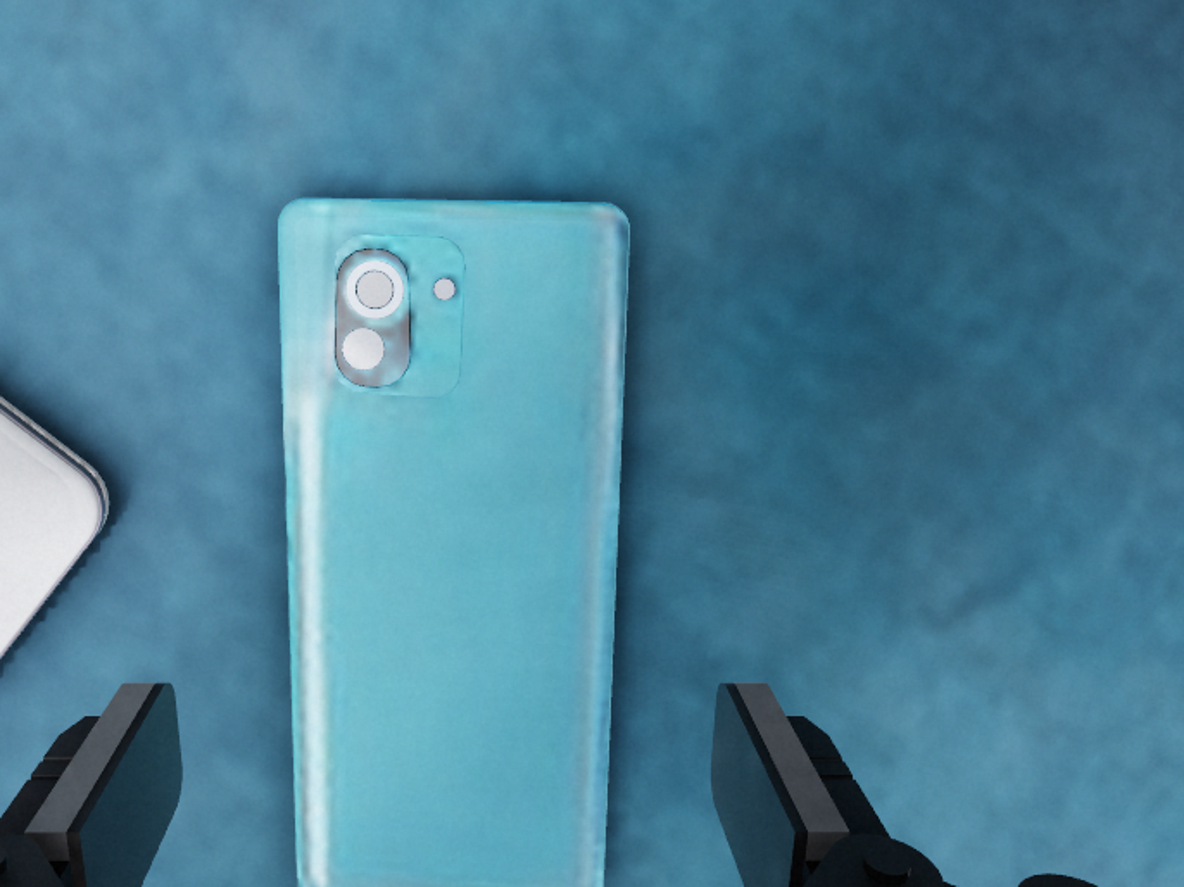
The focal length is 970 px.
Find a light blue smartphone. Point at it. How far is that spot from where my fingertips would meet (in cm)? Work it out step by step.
Where the fingertips would meet: at (446, 712), depth ≈ 16.0 cm
Light blue smartphone: at (446, 313), depth ≈ 20.6 cm
Forward = object depth - fingertip depth = 20.6 - 16.0 = 4.6 cm
Right of the fingertips ≈ -0.1 cm
Down from the fingertips ≈ -7.2 cm
Distance = √(forward² + right² + down²) = √(4.6² + (-0.1)² + (-7.2)²) = 8.5 cm
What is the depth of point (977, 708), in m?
0.228
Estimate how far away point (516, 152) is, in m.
0.210
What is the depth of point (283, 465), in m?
0.221
